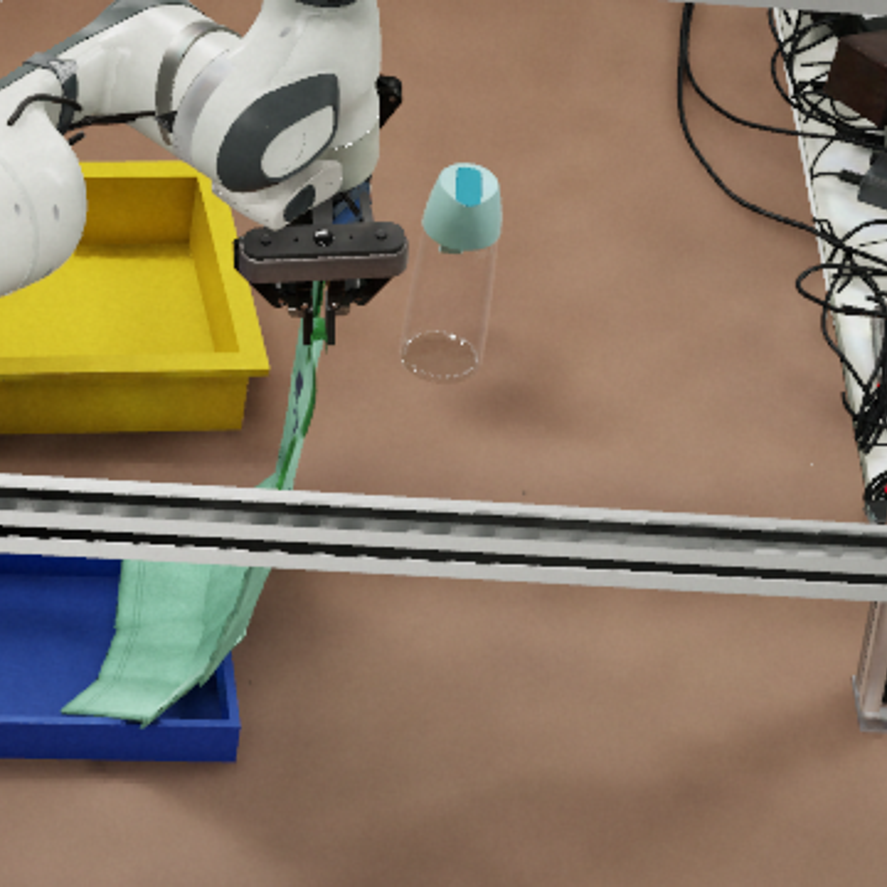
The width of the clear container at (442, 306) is 0.07 m.
